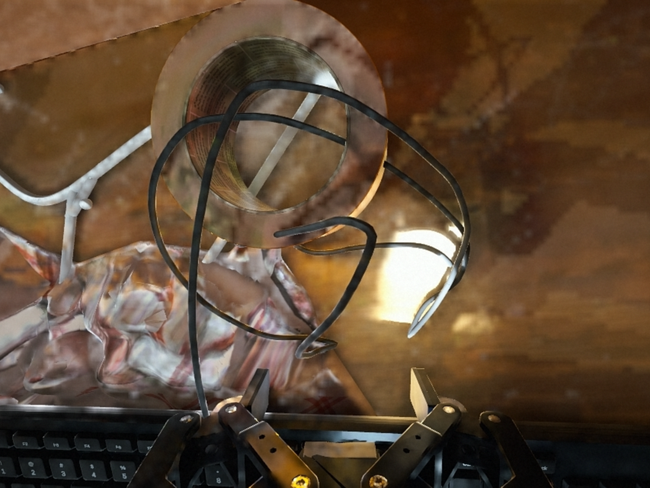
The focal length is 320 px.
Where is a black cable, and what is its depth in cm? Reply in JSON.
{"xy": [372, 114], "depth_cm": 12.6}
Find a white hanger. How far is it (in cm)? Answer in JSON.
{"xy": [81, 192], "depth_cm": 21.9}
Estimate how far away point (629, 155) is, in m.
0.18
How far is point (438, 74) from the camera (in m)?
0.19
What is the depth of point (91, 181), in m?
0.22
